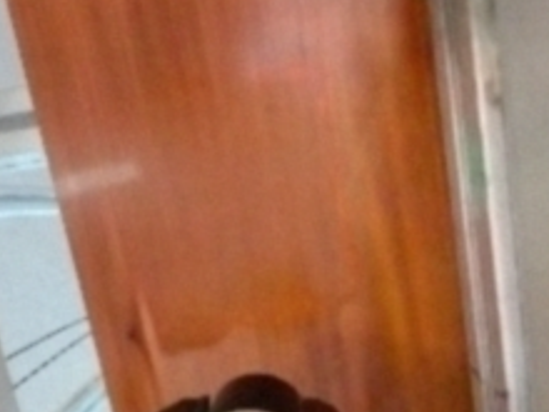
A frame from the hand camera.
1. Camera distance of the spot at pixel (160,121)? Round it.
20 centimetres
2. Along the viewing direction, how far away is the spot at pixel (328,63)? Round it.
20 centimetres
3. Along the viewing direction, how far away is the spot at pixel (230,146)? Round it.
20 centimetres
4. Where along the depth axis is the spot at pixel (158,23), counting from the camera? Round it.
20 centimetres
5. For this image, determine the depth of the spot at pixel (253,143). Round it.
20 centimetres
